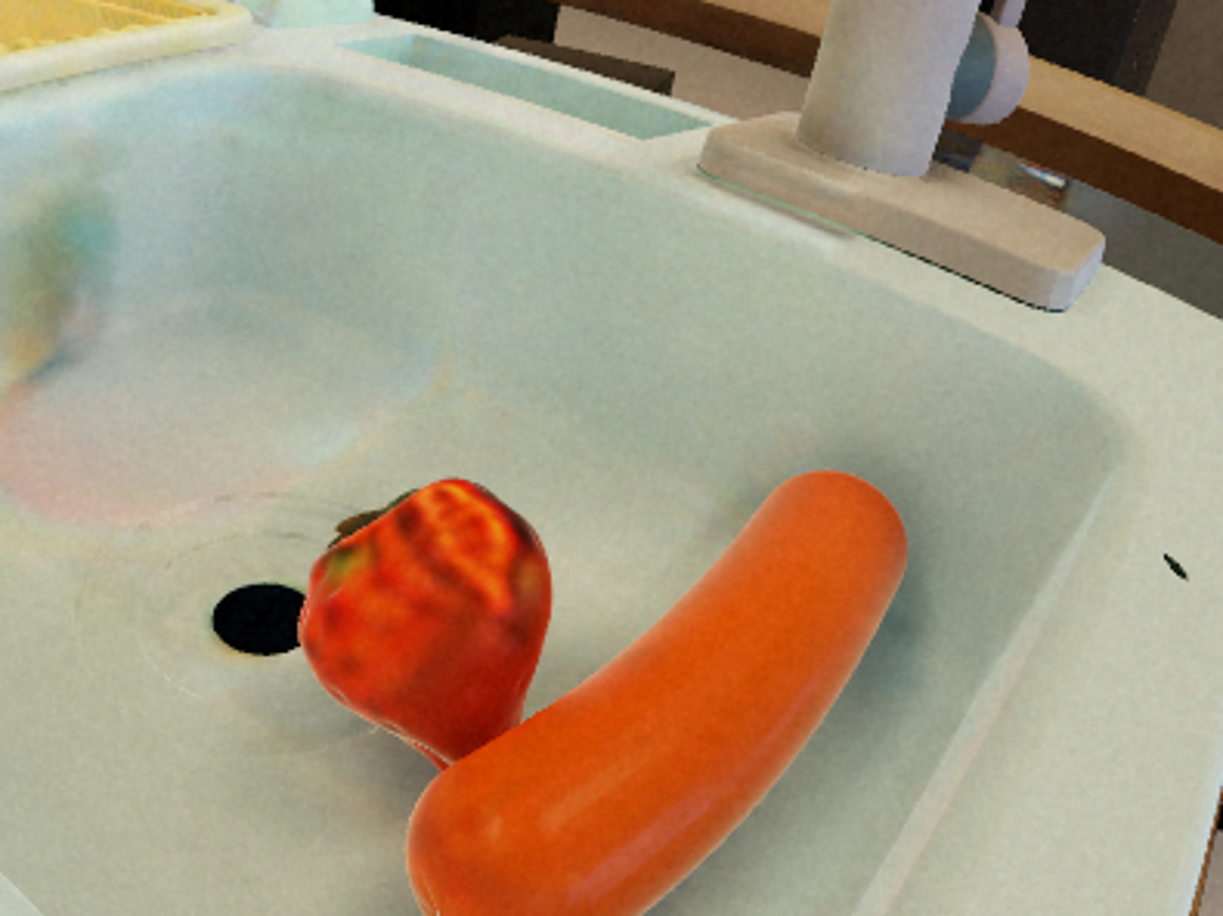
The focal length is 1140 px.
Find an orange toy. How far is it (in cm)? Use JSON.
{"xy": [478, 852], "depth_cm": 11.6}
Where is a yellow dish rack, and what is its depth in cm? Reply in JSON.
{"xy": [113, 13], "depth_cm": 23.0}
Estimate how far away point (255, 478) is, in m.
0.20
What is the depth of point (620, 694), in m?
0.14
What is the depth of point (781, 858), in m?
0.16
